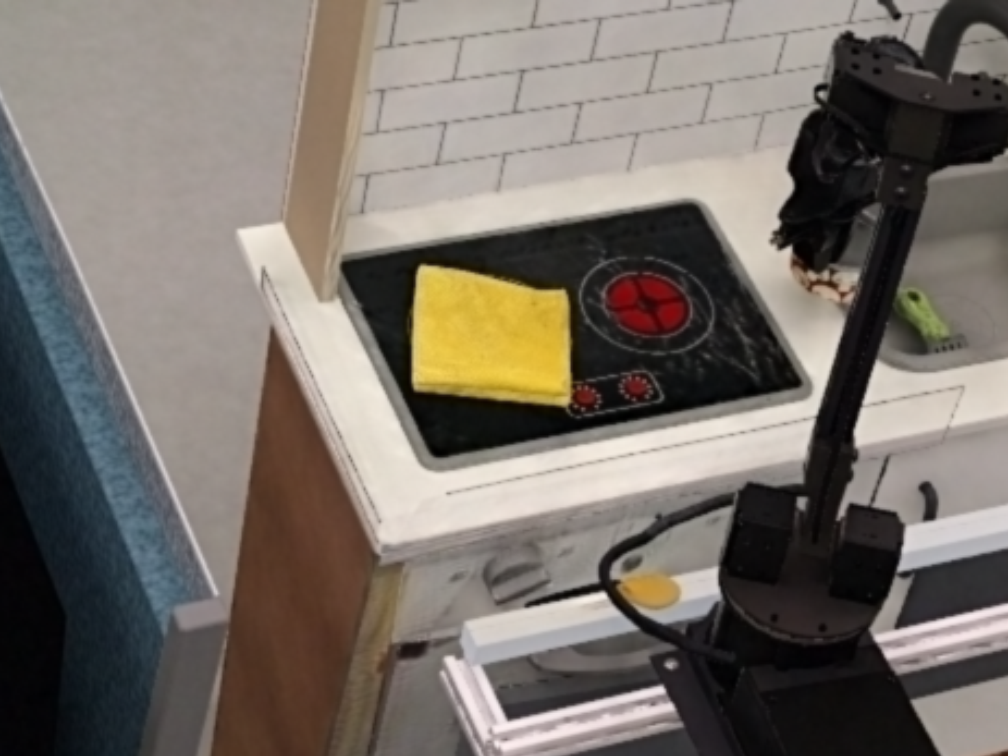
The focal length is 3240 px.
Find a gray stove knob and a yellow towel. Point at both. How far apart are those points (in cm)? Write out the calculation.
Gray stove knob: pixel (525, 567), depth ≈ 206.9 cm
Yellow towel: pixel (523, 345), depth ≈ 210.9 cm
Difference in the image plane ≈ 14.3 cm
Depth difference = 210.9 - 206.9 = 4.0 cm
Straight-line distance = √(difference in the image plane² + depth difference²) = √(14.3² + 4.0²) = 14.8 cm
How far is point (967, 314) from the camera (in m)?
2.339
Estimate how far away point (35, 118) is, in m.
3.153
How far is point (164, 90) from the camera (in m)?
3.217
